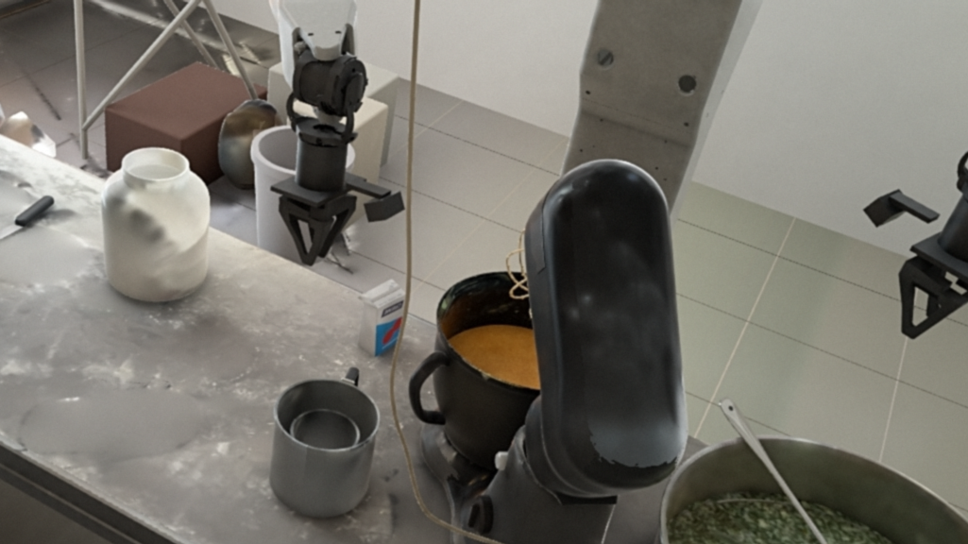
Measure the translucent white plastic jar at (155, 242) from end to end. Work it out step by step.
True size ≈ 21.9 cm
Edges: (155, 148), (155, 301)
Size in pixels = 301 − 148 = 153 px
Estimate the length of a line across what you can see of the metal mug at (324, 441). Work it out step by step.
True size ≈ 16.6 cm
Edges: (319, 517), (330, 378)
Size in pixels = √((330 − 319)² + (517 − 378)²) = 139 px
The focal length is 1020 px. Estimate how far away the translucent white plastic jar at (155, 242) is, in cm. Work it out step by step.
Depth = focal length × true size ÷ size in pixels = 1020 × 21.9 ÷ 153 = 146.0 cm
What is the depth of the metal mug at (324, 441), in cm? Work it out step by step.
Depth = focal length × true size ÷ size in pixels = 1020 × 16.6 ÷ 139 = 121.8 cm
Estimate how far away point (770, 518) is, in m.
1.28
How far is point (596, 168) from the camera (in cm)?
95.4
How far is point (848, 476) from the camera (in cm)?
128.1
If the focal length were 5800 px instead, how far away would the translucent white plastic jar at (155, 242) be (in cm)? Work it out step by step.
Depth = focal length × true size ÷ size in pixels = 5800 × 21.9 ÷ 153 = 830.2 cm
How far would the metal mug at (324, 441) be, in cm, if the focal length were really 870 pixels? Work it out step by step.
Depth = focal length × true size ÷ size in pixels = 870 × 16.6 ÷ 139 = 103.9 cm
